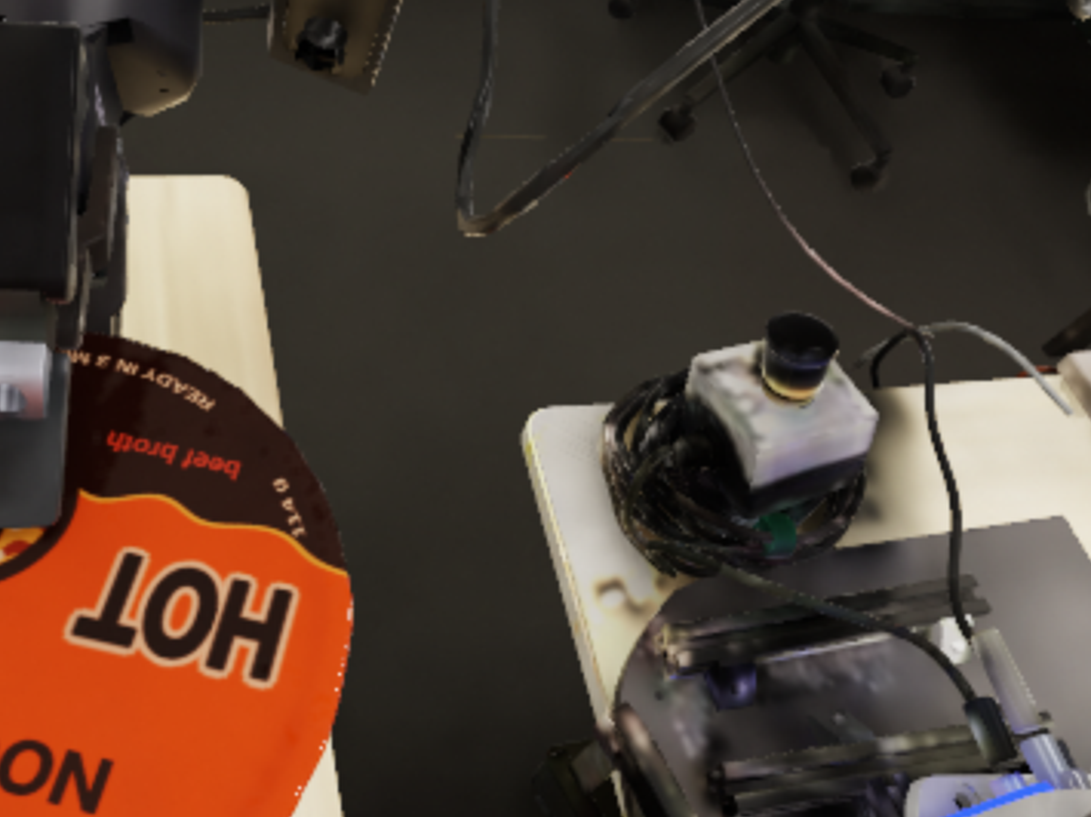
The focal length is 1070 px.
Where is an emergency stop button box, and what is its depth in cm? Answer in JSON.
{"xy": [736, 416], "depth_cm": 58.0}
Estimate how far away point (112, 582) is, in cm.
22.5
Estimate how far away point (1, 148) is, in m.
0.22
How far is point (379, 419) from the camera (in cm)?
152.6
